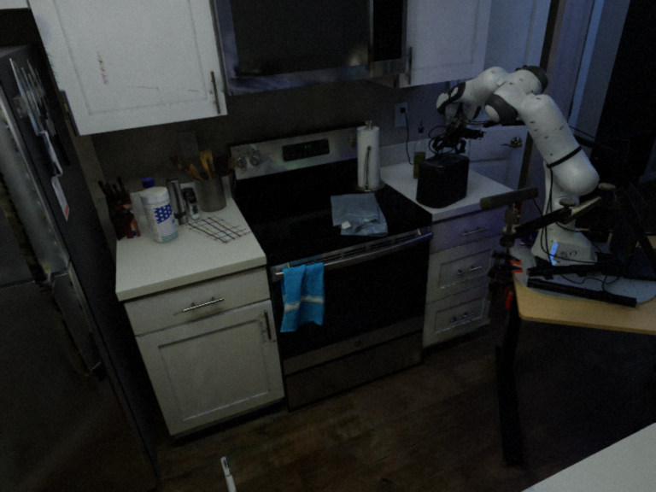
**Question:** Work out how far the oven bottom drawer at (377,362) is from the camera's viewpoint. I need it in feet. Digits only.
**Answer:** 7.3

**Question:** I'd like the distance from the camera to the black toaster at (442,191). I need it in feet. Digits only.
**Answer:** 6.3

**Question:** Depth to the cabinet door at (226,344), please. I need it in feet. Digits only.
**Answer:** 6.0

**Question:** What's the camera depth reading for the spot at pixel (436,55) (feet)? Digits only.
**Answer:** 6.4

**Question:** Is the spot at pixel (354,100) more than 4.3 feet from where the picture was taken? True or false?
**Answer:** true

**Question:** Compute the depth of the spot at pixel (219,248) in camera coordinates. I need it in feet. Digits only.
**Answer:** 5.7

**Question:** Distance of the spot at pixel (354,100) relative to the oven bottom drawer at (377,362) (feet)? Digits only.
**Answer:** 4.4

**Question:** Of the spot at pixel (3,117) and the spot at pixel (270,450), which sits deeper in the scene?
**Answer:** spot at pixel (270,450)

